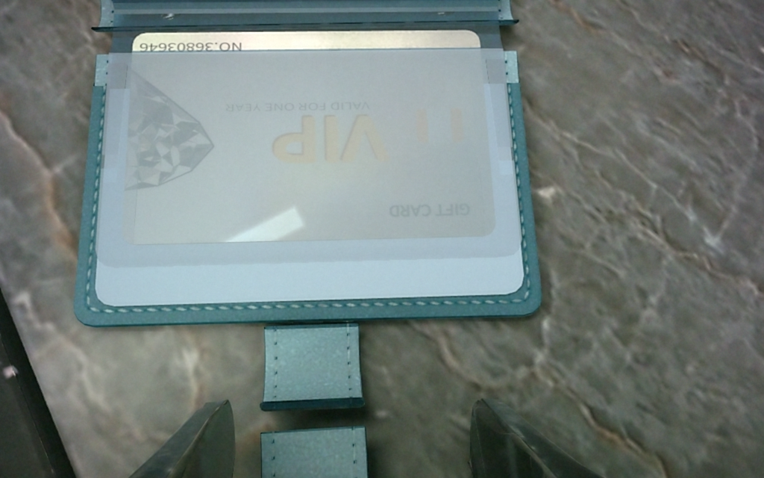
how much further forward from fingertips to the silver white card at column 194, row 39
approximately 8.9 cm
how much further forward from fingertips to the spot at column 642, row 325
approximately 2.8 cm
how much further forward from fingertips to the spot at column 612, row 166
approximately 6.3 cm
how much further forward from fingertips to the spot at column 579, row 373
approximately 1.8 cm
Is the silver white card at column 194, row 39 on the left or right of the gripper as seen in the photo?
left
